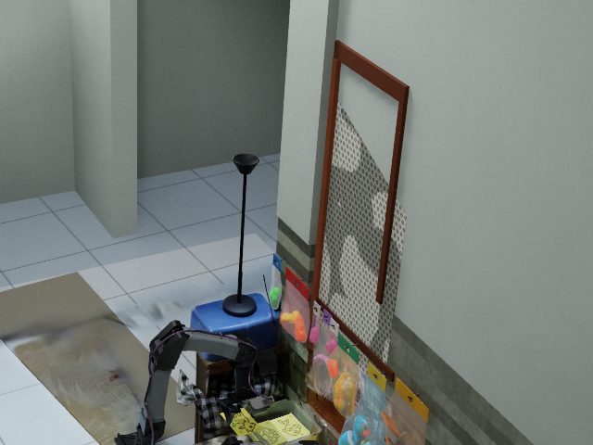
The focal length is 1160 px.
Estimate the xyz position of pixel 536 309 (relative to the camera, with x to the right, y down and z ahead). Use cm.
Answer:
(54.4, 19.6, 262.6)

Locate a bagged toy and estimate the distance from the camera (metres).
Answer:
(402, 423), 3.162 metres

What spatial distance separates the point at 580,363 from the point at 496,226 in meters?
0.378

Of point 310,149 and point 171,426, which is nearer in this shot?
point 310,149

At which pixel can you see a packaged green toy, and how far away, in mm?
(275, 291), 3664 mm

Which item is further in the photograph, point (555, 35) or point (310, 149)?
point (310, 149)

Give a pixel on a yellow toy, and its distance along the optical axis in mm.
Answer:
(339, 371), 3385 mm

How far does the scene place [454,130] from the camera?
277.6 cm

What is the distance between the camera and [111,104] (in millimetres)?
4894

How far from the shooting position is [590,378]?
2.508 meters

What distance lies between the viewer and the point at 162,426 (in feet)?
11.431

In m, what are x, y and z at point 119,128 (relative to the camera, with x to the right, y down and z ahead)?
(-0.755, -0.403, 4.967)

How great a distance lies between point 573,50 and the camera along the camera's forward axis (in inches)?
93.09

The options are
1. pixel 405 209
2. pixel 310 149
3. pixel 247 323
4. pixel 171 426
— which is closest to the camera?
pixel 405 209

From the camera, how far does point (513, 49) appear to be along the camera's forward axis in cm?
252.8

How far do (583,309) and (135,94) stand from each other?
9.382 ft

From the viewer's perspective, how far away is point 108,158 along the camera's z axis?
16.578 feet

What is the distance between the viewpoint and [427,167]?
2905mm

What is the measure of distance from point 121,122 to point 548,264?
109.43 inches

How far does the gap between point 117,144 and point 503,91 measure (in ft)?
8.885
